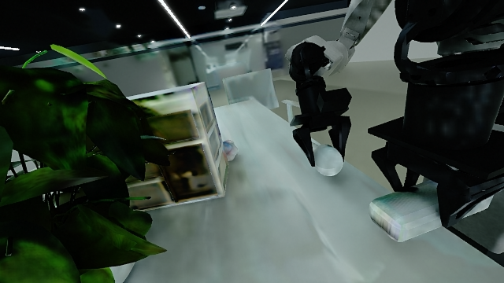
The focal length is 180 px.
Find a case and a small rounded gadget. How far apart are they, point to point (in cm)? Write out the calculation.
Case: at (420, 207), depth ~ 19.1 cm
Small rounded gadget: at (334, 165), depth ~ 32.7 cm
Difference in the image plane ~ 4.0 cm
Depth difference = 32.7 - 19.1 = 13.6 cm
Total distance = sqrt(difference in the image plane**2 + depth difference**2) = sqrt(4.0**2 + 13.6**2) = 14.2 cm
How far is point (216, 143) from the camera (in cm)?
45.1
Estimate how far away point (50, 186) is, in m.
0.14
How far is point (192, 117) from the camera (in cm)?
33.6
